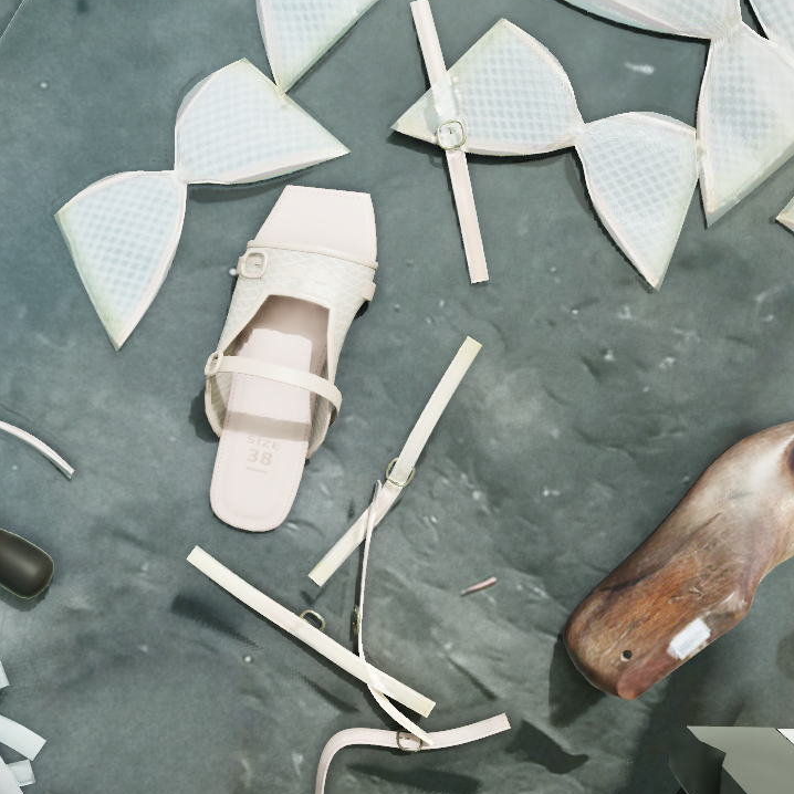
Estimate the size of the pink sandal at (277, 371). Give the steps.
Actual span ≈ 24.9 cm
Edge pixels: (232, 525), (331, 189)
Span in pixels = sqrt((331 - 232)^2 + (525 - 189)^2) = 350 px
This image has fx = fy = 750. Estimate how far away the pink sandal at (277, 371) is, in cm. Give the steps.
Distance = focal length * actual span / span in pixels = 750 * 24.9 / 350 = 53.4 cm
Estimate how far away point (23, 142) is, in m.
0.530
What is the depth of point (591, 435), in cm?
54.4
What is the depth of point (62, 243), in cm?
53.5
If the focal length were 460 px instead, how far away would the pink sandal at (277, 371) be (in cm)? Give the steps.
Distance = focal length * actual span / span in pixels = 460 * 24.9 / 350 = 32.7 cm
